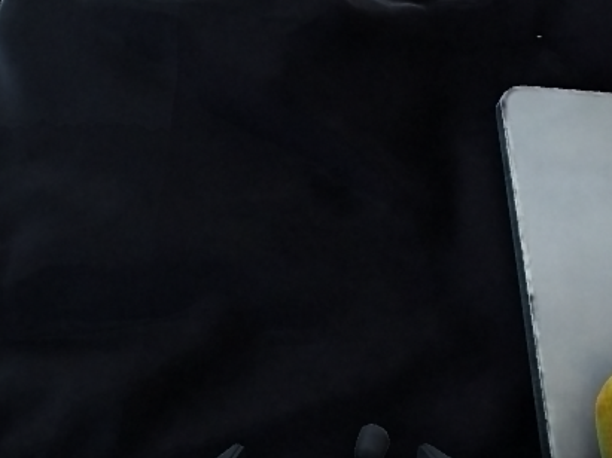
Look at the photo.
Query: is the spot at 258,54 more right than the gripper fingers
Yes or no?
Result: no
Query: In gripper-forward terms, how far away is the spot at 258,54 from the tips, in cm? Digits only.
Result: 8.2
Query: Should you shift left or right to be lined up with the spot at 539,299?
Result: right
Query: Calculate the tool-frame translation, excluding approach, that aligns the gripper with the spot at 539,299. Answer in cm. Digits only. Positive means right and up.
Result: [6.2, 2.9]
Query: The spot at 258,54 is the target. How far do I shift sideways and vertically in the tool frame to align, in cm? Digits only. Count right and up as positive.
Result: [-2.4, 9.3]
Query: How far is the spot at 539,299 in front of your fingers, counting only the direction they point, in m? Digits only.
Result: 0.029
